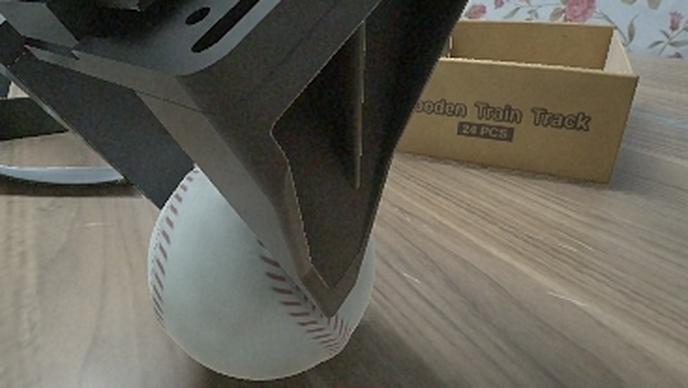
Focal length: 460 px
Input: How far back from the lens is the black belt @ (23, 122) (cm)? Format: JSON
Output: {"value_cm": 34.7}
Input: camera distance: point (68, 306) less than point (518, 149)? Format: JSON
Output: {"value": true}
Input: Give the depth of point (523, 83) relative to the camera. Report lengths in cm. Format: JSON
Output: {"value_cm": 26.7}
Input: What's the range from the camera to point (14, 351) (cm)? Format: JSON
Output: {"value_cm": 15.5}
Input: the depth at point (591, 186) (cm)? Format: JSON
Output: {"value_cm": 27.5}
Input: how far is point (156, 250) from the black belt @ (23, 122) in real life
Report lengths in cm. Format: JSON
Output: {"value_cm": 31.8}
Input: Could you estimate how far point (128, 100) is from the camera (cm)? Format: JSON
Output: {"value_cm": 13.6}
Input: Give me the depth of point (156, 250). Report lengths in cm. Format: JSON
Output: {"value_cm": 12.0}
